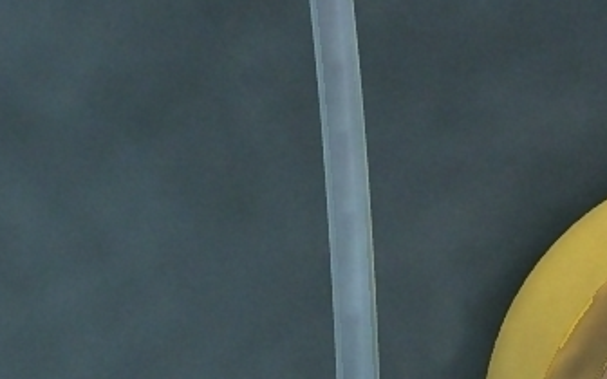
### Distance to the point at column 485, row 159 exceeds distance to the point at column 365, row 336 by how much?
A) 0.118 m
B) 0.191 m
A) 0.118 m

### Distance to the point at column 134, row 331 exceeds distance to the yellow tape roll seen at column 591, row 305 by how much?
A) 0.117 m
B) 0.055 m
B) 0.055 m

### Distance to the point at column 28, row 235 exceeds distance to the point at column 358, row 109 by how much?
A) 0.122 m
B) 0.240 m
A) 0.122 m

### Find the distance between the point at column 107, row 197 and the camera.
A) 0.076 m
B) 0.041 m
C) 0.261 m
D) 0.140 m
C) 0.261 m

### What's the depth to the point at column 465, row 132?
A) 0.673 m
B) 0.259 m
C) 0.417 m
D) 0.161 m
B) 0.259 m

